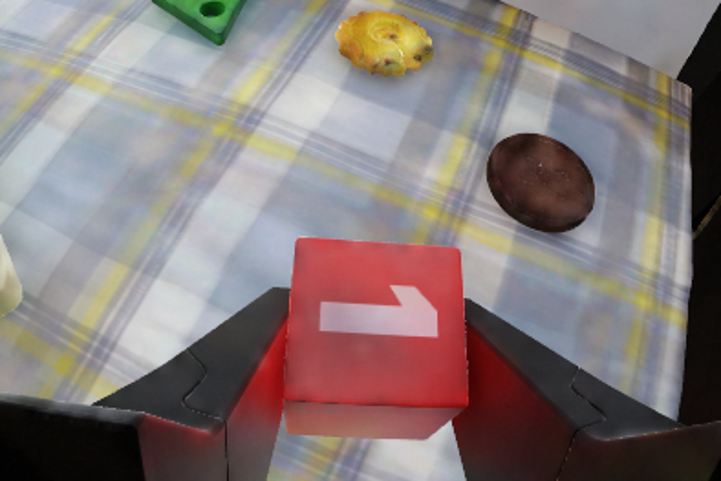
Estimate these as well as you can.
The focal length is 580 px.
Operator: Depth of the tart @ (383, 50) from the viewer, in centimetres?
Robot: About 24.0 centimetres from the camera.
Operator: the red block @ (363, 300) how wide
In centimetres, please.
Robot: Somewhere near 2.9 centimetres.
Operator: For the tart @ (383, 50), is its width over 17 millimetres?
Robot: yep
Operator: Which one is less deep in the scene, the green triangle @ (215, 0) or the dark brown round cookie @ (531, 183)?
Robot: The dark brown round cookie is in front.
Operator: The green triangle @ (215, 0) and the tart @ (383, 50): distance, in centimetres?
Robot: About 8.4 centimetres apart.
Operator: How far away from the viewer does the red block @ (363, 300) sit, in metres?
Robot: About 0.096 metres.
